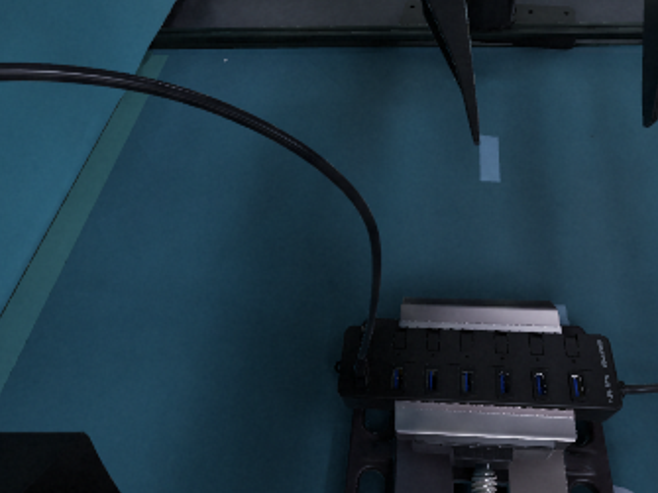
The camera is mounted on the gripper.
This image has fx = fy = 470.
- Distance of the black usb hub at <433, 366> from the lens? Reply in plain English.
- Measured from the camera, the black usb hub at <433, 366> is 27.0 centimeters away.
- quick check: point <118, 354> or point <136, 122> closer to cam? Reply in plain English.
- Comparing point <118, 354> and point <136, 122>, the smaller distance from the camera belongs to point <118, 354>.
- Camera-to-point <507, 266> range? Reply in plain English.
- The estimated depth of point <507, 266> from the camera is 36.3 centimeters.
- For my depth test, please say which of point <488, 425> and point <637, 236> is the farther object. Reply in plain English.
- Of point <488, 425> and point <637, 236>, the more remote from the camera is point <637, 236>.
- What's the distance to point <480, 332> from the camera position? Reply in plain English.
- Judging by eye, point <480, 332> is 27.9 centimeters from the camera.
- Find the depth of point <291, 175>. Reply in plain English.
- The camera is separated from point <291, 175> by 45.7 centimeters.
